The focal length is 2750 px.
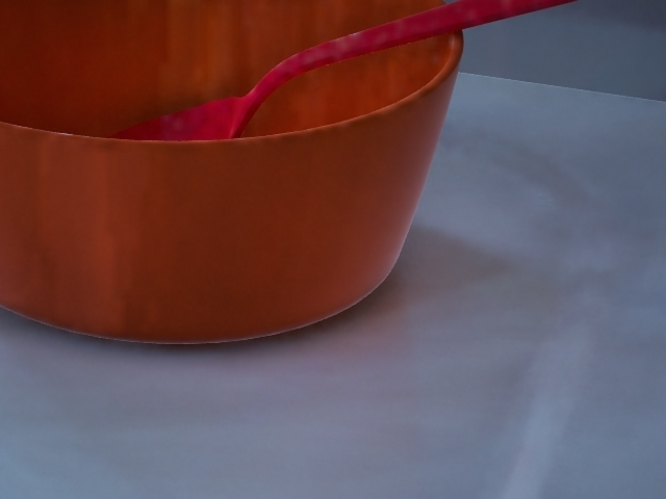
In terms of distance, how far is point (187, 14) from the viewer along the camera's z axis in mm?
594

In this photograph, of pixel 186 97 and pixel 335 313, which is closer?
pixel 335 313

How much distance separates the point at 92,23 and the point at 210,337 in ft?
0.315

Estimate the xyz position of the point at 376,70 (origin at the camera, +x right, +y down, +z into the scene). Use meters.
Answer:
(0.009, -0.038, 0.578)

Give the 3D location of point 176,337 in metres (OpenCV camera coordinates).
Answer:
(-0.030, 0.017, 0.526)

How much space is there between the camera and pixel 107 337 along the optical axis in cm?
52.8

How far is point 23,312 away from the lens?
0.531 m

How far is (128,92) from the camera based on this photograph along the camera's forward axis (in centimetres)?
59.7

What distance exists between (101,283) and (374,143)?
5.7 centimetres

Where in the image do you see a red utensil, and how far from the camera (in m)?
[435,22], 0.544 m

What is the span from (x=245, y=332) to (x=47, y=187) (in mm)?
52

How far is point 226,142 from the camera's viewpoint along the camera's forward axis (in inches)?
19.42

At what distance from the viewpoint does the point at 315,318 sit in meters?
0.536

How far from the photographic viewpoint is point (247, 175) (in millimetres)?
499

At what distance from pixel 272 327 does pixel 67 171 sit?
0.189ft

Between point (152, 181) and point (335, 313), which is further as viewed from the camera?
point (335, 313)

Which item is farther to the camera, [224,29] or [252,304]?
[224,29]

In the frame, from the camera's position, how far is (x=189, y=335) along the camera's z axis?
1.724 feet
